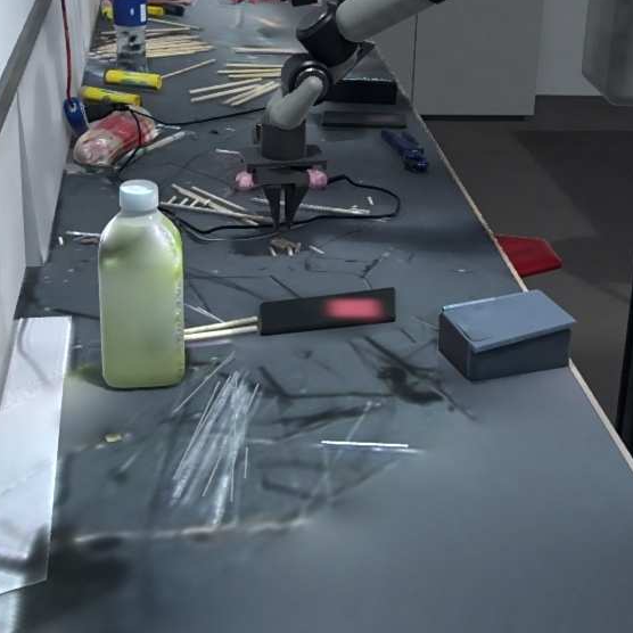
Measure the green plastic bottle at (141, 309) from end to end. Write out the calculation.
Real size ≈ 17.8 cm
Edges: (138, 212), (144, 386)
Size in the image = √((144 - 138)² + (386 - 212)²) = 174 px
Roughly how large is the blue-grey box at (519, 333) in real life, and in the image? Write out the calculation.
Real size ≈ 15.6 cm
Edges: (438, 347), (576, 324)
Size in the image = √((576 - 438)² + (347 - 324)²) = 140 px
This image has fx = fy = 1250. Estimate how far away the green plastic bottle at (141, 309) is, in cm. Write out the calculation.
Depth = focal length · real size / size in the image = 1250 · 17.8 / 174 = 127.9 cm
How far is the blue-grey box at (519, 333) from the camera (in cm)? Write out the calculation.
Depth = focal length · real size / size in the image = 1250 · 15.6 / 140 = 139.3 cm
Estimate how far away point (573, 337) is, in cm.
318.6
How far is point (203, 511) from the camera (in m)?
1.07
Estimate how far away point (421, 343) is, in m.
1.41
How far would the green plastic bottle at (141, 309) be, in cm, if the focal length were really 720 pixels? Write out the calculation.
Depth = focal length · real size / size in the image = 720 · 17.8 / 174 = 73.7 cm
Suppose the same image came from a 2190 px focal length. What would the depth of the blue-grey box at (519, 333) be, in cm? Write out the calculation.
Depth = focal length · real size / size in the image = 2190 · 15.6 / 140 = 244.0 cm
